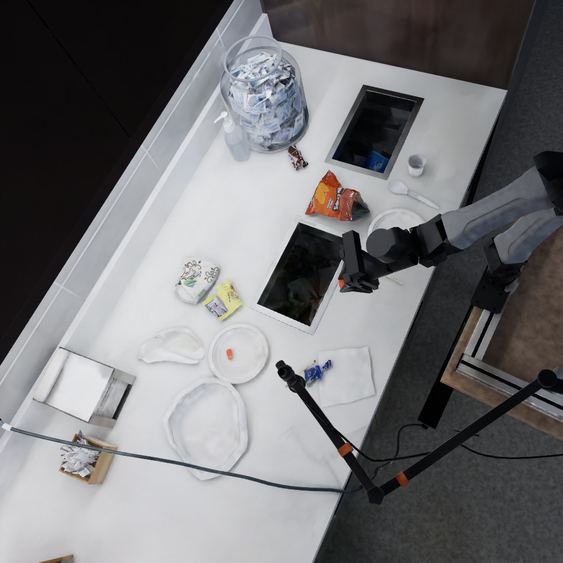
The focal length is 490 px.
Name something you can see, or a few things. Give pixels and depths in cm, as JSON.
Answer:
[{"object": "small white plate", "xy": [245, 368], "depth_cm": 120.8}, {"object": "orange packet", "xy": [334, 194], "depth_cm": 126.8}, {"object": "large white plate", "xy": [219, 445], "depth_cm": 114.2}, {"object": "napkin dispenser", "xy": [77, 388], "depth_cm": 115.8}, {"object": "plastic spoon", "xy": [397, 188], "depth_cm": 131.0}]

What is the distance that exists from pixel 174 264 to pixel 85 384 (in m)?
0.389

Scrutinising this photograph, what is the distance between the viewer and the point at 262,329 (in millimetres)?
1239

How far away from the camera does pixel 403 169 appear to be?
1330 millimetres

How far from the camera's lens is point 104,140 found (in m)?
0.668

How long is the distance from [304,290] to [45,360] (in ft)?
2.477

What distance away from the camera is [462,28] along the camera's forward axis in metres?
1.251

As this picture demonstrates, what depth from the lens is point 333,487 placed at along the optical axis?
1073mm

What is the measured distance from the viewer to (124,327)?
1316 millimetres

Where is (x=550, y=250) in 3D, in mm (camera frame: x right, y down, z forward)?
(666, -76, 1218)

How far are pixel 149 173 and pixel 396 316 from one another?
29.12 inches

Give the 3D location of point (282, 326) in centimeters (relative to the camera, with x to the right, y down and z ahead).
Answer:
(0.3, 11.4, 123.1)

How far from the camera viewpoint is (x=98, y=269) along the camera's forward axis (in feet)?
4.120

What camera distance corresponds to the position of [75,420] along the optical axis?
124.6 cm

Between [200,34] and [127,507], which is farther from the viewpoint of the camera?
[127,507]

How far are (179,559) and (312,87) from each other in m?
1.311

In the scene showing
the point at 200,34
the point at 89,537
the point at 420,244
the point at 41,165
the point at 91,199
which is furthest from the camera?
the point at 89,537
